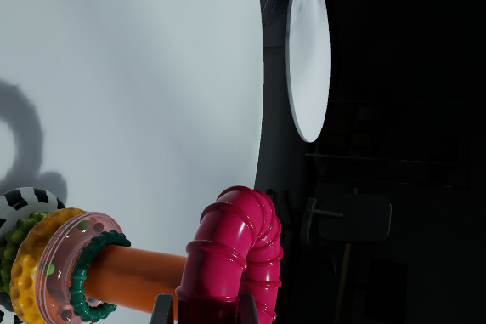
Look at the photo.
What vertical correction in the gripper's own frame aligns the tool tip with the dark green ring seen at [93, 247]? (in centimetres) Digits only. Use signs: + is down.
1.3
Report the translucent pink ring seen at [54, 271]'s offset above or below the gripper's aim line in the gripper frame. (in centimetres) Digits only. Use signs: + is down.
2.4
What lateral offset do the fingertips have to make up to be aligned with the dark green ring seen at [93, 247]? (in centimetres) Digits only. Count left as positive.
7.8
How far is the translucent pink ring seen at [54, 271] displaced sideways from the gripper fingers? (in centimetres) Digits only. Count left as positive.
9.9
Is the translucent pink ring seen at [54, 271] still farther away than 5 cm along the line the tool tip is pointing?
yes
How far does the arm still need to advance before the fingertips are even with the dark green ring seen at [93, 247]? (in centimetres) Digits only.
11.7
